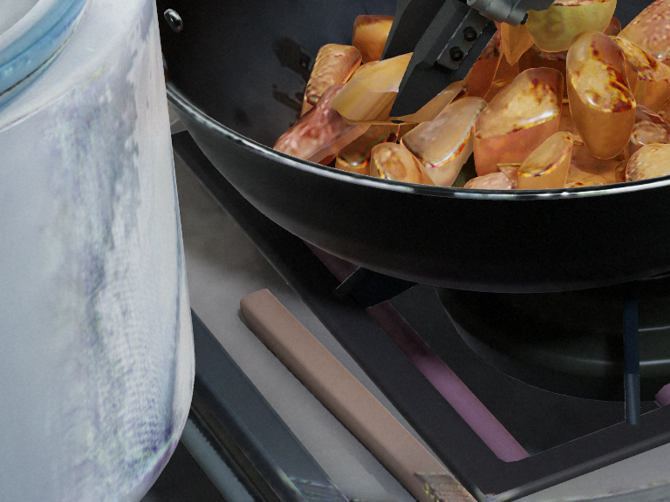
| measured distance the brown wooden handle at pixel [303, 359] to the black burner grate at pixel [312, 277] | 7.0cm. |
| depth reading for the black burner grate at pixel [312, 277] | 126.3cm. |
| lens-to-brown wooden handle at pixel [303, 359] distance | 120.1cm. |
